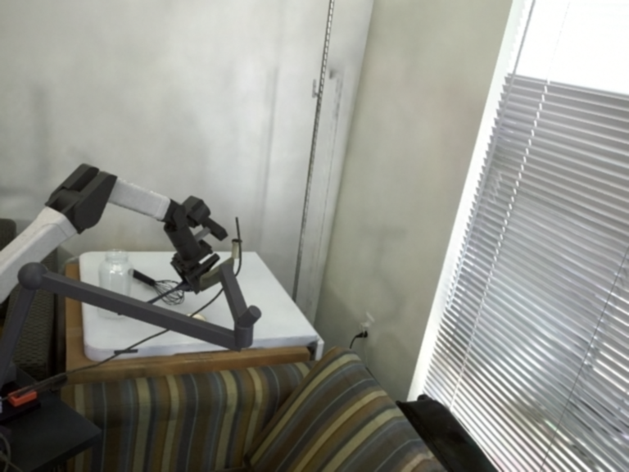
the spot at pixel [336, 15] camera distance:
2.1 m
the spot at pixel [375, 342] depth:
2.1 m
the spot at pixel [375, 342] to the spot at pixel [336, 15] straight line:
1.2 m
the spot at pixel [278, 106] depth estimate:
2.1 m
true distance the spot at pixel [405, 148] to the spot at pixel [278, 106]:
0.5 m
the spot at pixel [95, 71] distance from the spot at pixel [351, 456]:
1.5 m
nearer the camera, the spot at pixel [351, 456] or the spot at pixel [405, 148]:
the spot at pixel [351, 456]
the spot at pixel [95, 71] distance to camera:
1.9 m
